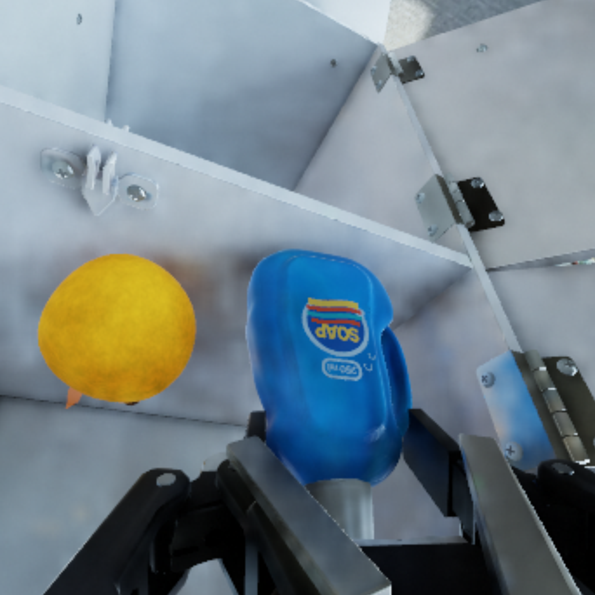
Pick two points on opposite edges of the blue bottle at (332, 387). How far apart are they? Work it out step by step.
Real span ≈ 9.2 cm
Opposite edges: (305, 250), (351, 478)
Span in pixels = √((351 - 305)² + (478 - 250)²) = 233 px
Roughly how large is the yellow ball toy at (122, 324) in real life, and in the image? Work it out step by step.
Real span ≈ 6.1 cm
Opposite edges: (78, 391), (161, 266)
Span in pixels = √((161 - 78)² + (391 - 266)²) = 150 px
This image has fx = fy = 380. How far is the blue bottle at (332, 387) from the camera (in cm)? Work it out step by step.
Distance from the camera = focal length · real span / span in pixels = 380 · 9.2 / 233 = 15.0 cm
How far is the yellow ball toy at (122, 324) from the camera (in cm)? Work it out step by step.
Distance from the camera = focal length · real span / span in pixels = 380 · 6.1 / 150 = 15.5 cm
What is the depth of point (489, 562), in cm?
6.9
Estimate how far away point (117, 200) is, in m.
0.157
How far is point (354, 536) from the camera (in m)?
0.114
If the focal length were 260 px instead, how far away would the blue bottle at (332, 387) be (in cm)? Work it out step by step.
Distance from the camera = focal length · real span / span in pixels = 260 · 9.2 / 233 = 10.3 cm
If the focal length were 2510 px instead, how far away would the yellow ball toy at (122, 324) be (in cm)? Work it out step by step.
Distance from the camera = focal length · real span / span in pixels = 2510 · 6.1 / 150 = 102.1 cm
